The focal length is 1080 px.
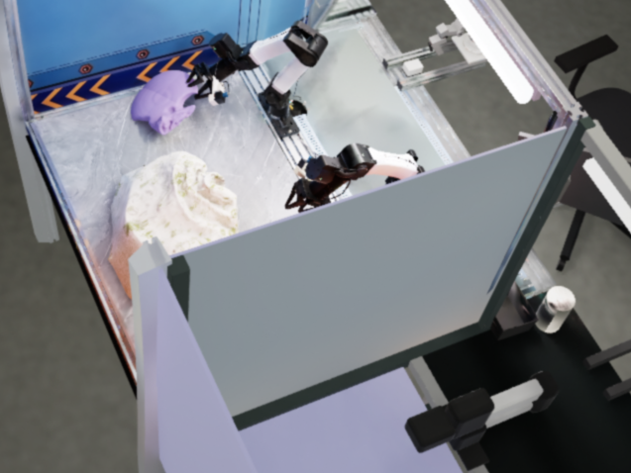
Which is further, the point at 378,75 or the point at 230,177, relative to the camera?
the point at 378,75

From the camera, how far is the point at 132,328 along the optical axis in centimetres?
315.8

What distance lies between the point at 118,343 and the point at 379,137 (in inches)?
45.11

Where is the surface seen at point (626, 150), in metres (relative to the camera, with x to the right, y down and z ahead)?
(1.186, -0.327, 4.135)

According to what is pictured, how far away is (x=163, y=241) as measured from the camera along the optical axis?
3.212 m

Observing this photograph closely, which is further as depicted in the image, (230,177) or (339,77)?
(339,77)

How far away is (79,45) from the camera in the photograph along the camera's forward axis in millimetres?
3445

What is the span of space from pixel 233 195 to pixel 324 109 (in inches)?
22.30

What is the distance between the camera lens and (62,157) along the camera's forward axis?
3.469m

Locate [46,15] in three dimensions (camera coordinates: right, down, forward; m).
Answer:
(-0.815, -0.670, 3.282)

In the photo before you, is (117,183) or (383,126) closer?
(117,183)

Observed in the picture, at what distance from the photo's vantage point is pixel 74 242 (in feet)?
11.101

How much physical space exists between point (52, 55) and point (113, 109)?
0.277 meters

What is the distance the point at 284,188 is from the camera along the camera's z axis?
137.82 inches

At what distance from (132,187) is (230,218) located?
0.314 meters

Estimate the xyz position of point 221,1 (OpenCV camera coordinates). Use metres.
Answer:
(-0.310, -0.774, 3.570)

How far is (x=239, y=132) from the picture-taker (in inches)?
141.98

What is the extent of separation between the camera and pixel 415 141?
3679 mm

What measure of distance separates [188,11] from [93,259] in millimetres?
887

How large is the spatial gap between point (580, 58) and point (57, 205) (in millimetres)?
2004

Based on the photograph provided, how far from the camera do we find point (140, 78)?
3701mm
